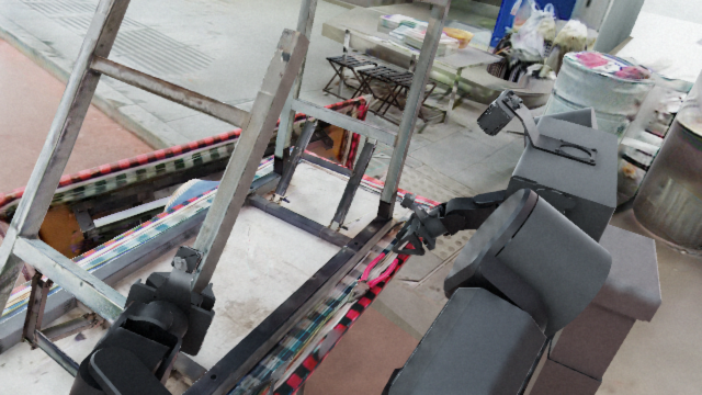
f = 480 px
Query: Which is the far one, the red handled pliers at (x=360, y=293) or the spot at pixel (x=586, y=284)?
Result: the red handled pliers at (x=360, y=293)
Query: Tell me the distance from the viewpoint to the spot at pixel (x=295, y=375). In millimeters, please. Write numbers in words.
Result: eight hundred fifty-five millimetres
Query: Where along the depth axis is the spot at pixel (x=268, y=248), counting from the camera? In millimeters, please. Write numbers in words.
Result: one thousand one hundred fifty-four millimetres
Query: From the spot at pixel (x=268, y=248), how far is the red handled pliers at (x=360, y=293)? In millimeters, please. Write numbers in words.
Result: two hundred sixty millimetres
